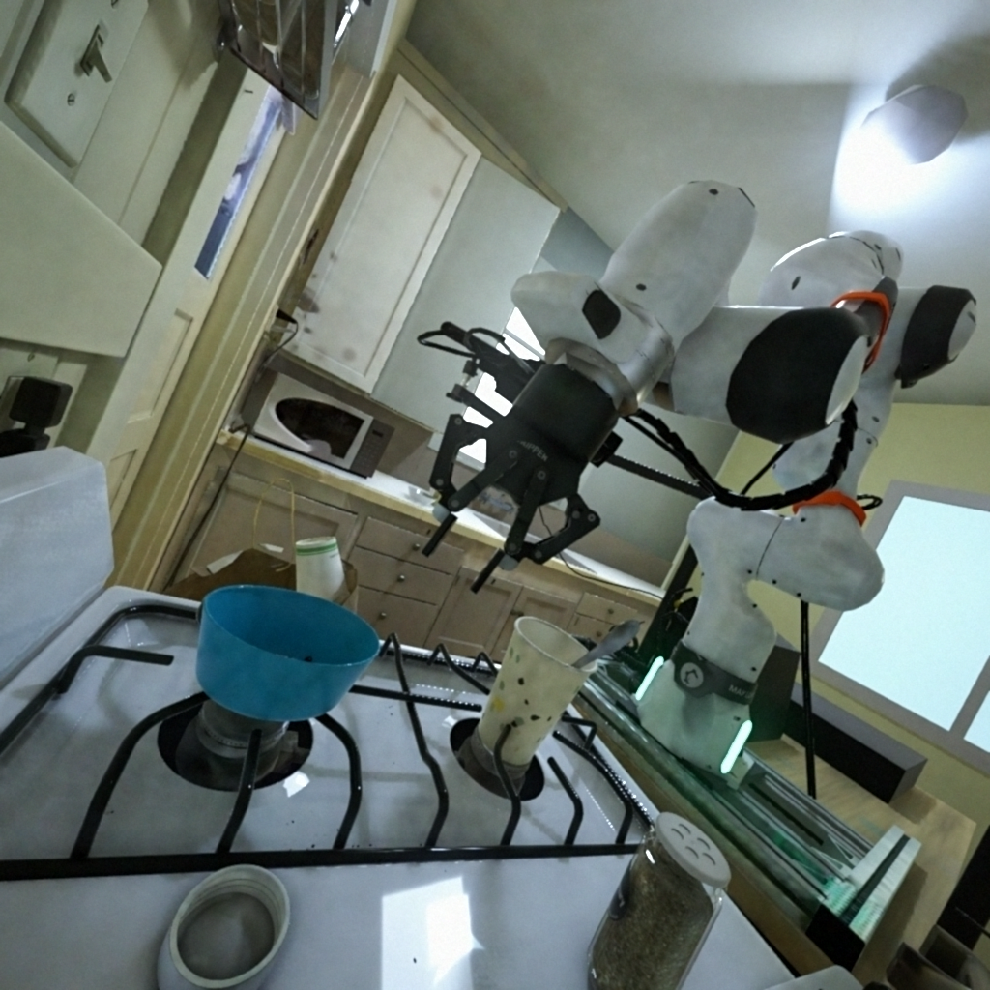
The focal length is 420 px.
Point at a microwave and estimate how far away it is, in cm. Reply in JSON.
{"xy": [287, 406], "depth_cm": 149.7}
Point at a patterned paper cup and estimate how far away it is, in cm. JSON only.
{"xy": [536, 692], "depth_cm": 36.5}
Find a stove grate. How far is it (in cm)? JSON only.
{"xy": [89, 867], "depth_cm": 18.0}
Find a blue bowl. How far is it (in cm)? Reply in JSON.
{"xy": [247, 614], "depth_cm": 32.1}
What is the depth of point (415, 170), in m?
1.678
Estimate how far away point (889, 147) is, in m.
1.302
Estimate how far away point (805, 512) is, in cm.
58.8
